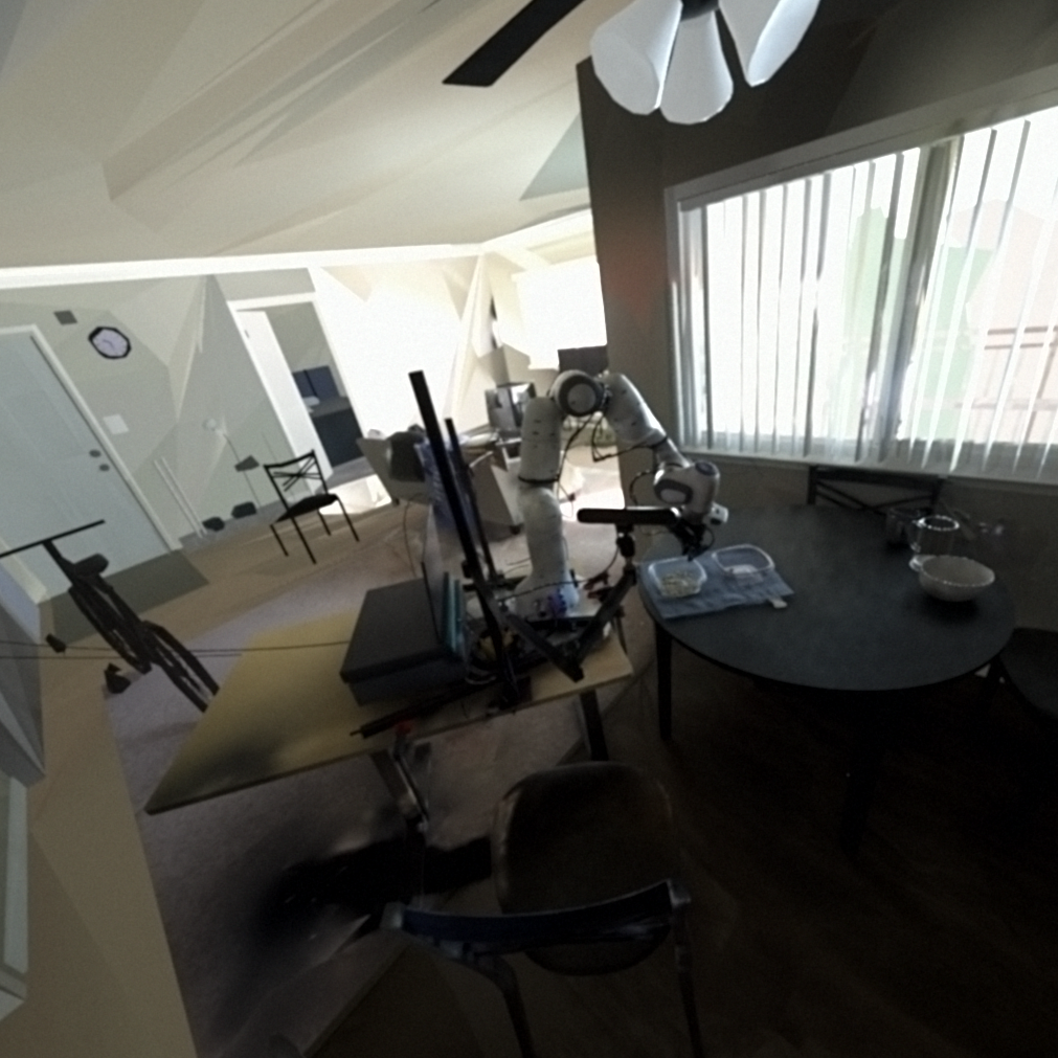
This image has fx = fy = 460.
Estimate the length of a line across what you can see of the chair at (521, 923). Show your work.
Real size ~ 44.5 cm
Opposite edges: (397, 935), (686, 909)
Size in pixels = sqrt((686 - 397)**2 + (935 - 909)**2) = 290 px
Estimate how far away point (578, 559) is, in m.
3.300
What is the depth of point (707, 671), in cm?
218.6
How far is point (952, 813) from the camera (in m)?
1.494
